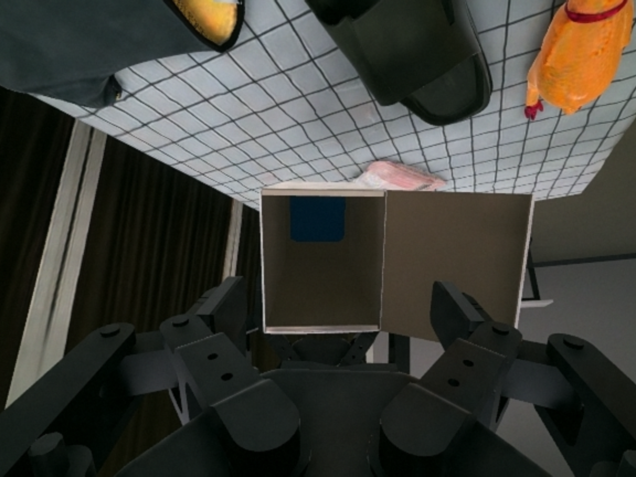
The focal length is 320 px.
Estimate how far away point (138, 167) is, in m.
0.745
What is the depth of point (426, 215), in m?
0.199
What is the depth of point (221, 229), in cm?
100.1
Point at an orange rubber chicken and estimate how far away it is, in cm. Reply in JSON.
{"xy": [568, 57], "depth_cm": 28.7}
